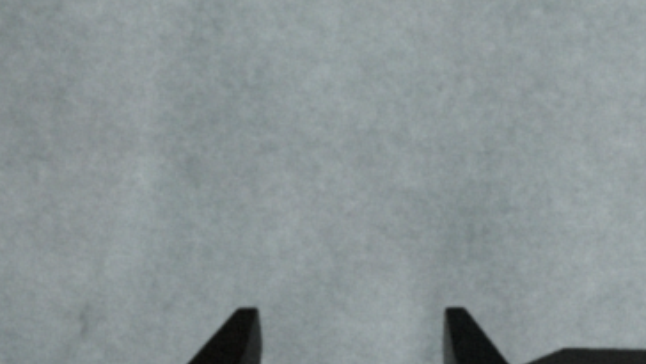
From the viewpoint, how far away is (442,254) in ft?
0.772

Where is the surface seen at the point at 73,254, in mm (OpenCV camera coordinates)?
(-80, 23, 239)

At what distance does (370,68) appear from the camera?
21.7cm

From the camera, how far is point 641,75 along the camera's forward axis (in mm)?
213

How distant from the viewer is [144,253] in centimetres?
24.0

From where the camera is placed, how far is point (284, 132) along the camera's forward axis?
225 millimetres

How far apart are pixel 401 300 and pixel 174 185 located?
83mm

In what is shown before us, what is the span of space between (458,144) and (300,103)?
0.166 ft

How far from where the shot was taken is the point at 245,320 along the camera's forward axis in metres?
0.126

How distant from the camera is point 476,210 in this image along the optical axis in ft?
0.754

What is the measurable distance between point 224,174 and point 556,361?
0.697 feet

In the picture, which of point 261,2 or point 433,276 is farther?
point 433,276

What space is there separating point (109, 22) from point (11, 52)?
0.102ft

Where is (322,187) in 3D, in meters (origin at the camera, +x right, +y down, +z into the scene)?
(0.000, 0.002, 0.230)

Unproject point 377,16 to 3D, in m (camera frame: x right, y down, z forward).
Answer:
(0.016, -0.049, 0.212)

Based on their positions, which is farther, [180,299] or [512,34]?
[180,299]

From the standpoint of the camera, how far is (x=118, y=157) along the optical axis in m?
0.230

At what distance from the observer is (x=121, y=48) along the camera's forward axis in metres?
0.219

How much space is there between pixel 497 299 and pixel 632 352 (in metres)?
0.226

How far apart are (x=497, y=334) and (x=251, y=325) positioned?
0.142 meters
